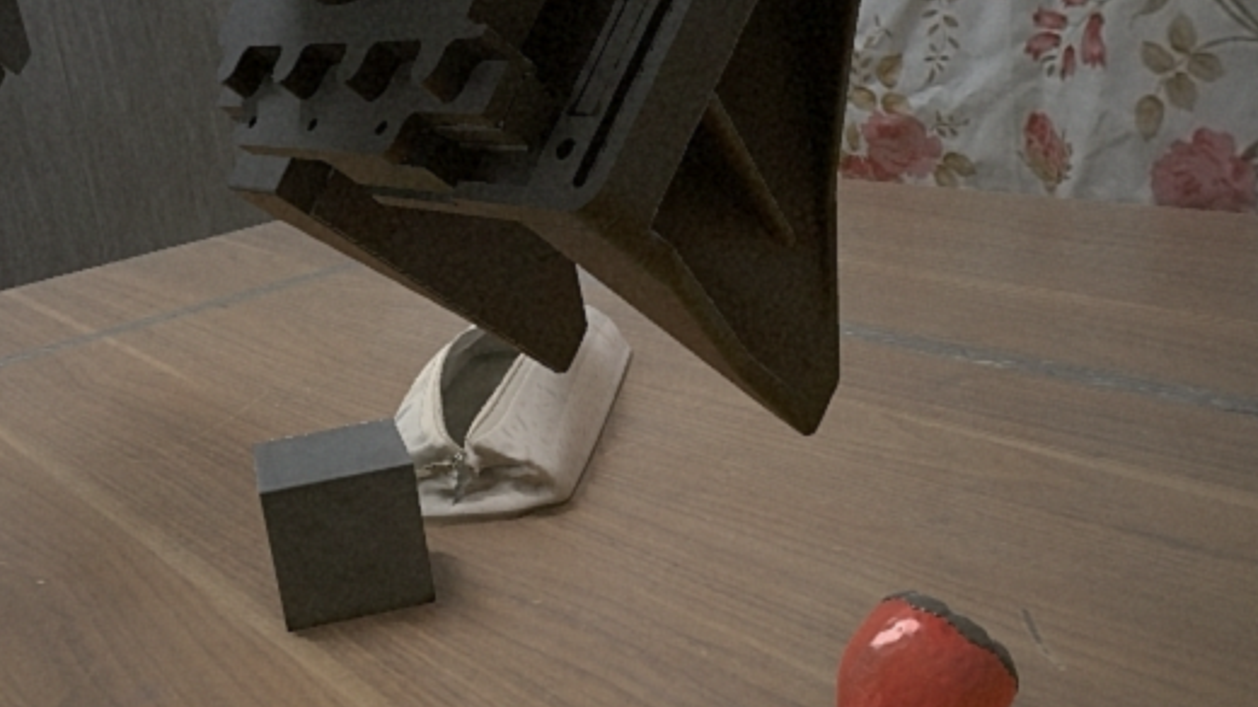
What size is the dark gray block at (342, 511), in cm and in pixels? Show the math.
True span ~ 7.1 cm
Endpoints: (326, 430), (364, 617)
Apparent span = sqrt((364 - 326)**2 + (617 - 430)**2) = 191 px
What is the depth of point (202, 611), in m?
0.535
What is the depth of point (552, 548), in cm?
54.1
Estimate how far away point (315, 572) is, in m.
0.501
